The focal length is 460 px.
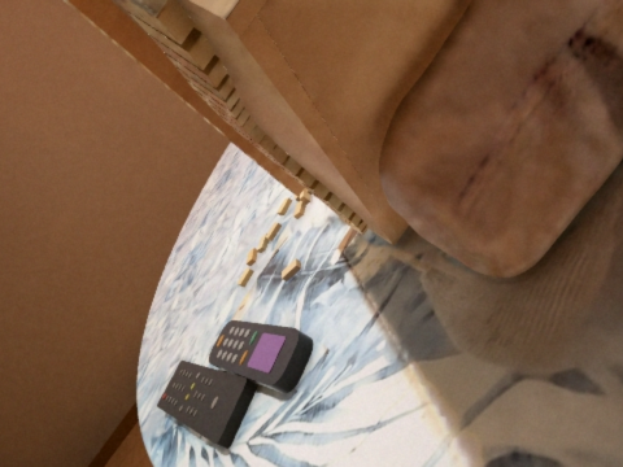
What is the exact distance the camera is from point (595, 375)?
164 mm

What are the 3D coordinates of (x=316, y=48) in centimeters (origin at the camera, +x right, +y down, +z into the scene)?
(0.1, -4.6, 11.5)

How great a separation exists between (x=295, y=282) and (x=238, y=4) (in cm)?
31.7

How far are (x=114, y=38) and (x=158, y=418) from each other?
400mm

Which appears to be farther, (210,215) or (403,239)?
(210,215)

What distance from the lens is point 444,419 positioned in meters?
0.201

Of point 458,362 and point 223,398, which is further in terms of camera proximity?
point 223,398

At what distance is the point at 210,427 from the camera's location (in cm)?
33.9

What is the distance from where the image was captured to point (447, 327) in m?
0.230

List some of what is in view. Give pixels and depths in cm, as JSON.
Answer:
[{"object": "large black remote", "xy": [216, 409], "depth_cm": 34.9}, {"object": "small black remote", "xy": [280, 356], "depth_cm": 31.2}, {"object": "smooth rounded slab", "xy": [531, 77], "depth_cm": 17.2}]

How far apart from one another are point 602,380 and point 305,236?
293 mm

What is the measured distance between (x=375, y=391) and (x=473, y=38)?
17.5 cm

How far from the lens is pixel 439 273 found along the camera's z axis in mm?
258

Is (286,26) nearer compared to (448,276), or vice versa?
(286,26)

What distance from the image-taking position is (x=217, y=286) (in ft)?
1.802

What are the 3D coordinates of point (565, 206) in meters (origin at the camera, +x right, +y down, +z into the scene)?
(0.107, -0.011, 0.194)

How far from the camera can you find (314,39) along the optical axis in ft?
0.368

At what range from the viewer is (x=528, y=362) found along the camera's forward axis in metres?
0.186
